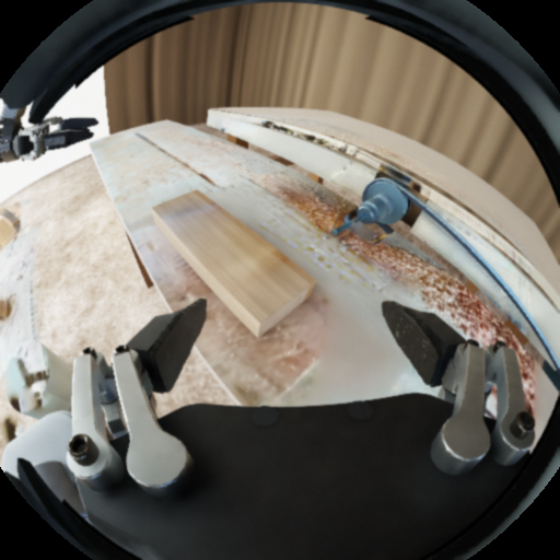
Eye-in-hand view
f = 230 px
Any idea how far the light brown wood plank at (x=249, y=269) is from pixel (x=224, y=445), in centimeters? Estimated: 20.8 cm.
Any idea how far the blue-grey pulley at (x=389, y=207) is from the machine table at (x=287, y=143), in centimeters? Estimated: 35.7 cm.
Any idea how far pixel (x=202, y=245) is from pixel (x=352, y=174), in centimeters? Estimated: 40.7 cm.
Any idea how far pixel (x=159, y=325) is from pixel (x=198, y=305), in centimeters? Estimated: 2.9 cm.
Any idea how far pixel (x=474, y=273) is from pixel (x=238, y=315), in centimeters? Estimated: 46.9 cm.
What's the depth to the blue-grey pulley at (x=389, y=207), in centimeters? It's about 39.7 cm away.
